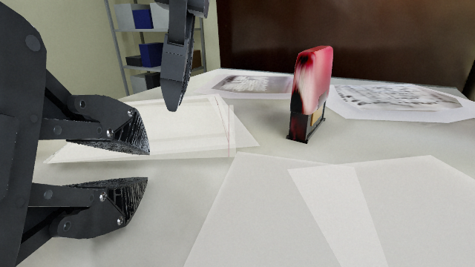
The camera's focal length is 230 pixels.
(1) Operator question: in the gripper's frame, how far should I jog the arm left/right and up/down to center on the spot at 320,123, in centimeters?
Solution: Move the gripper 18.0cm right and 5.4cm up.
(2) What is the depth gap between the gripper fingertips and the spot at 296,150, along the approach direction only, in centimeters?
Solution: Around 4.5cm to go.
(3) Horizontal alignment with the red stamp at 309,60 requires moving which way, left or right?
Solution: It's right for the red stamp at 309,60.
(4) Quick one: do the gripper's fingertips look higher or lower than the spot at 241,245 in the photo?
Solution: The gripper's fingertips are higher in the photo.
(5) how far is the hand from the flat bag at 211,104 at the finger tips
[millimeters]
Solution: My estimate: 174mm.
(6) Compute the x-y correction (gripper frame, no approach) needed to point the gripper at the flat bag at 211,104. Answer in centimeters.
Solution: Move the gripper 3.3cm right and 9.5cm up.
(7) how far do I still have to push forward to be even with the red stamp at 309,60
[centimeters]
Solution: Approximately 1.0cm.
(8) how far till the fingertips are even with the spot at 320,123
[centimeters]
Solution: Roughly 9.5cm ahead of the tips.
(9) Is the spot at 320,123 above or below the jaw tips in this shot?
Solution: In the shot, the spot at 320,123 is above the jaw tips.
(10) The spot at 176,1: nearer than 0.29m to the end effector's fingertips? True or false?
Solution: True.
